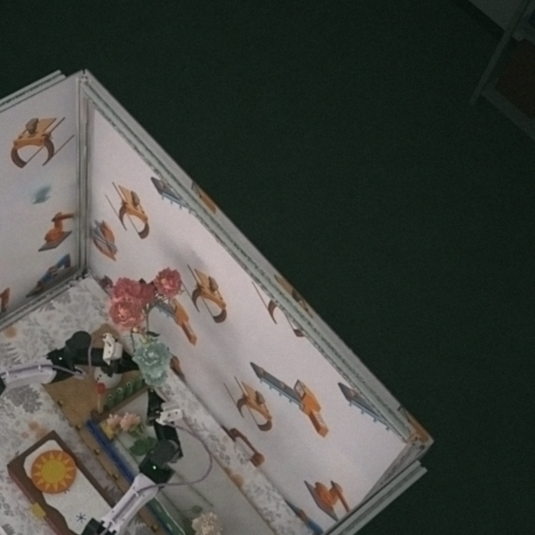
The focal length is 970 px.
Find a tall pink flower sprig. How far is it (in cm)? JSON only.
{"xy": [128, 313], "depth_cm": 243.3}
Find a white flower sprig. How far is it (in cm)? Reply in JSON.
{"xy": [200, 531], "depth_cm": 276.8}
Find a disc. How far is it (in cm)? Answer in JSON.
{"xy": [50, 468], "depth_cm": 280.3}
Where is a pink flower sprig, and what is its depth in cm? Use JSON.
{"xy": [166, 281], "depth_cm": 247.5}
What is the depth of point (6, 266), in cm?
297.7
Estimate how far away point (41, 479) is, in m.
2.78
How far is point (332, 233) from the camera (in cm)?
436.1
